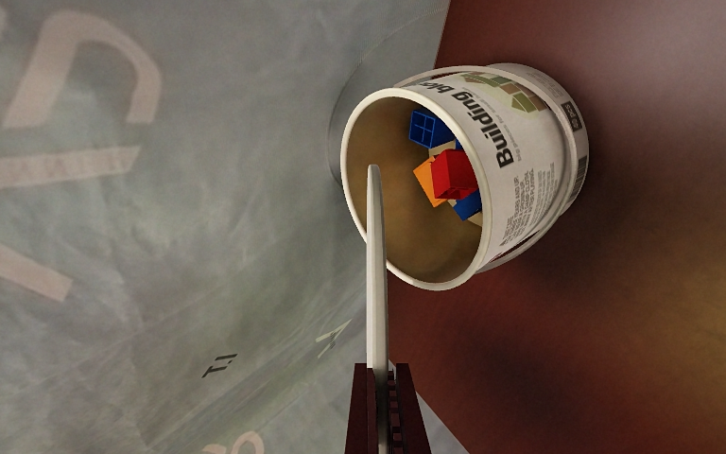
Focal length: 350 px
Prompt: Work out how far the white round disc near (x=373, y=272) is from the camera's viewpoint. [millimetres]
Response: 117 millimetres

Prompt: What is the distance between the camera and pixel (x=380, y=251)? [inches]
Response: 4.8 inches

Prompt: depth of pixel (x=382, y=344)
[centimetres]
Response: 10.9 centimetres

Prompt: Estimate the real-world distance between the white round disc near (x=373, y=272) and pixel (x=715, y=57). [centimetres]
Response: 27.0 centimetres

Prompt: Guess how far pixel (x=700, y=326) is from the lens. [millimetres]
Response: 277 millimetres

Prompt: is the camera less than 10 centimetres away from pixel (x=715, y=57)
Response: no

